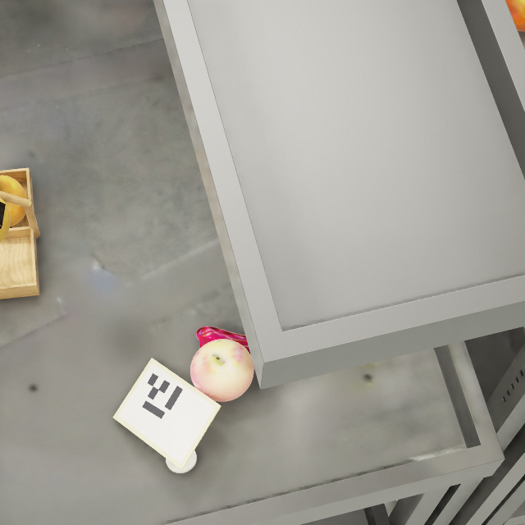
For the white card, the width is 0.1 m.
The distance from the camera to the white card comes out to 1.7 m.
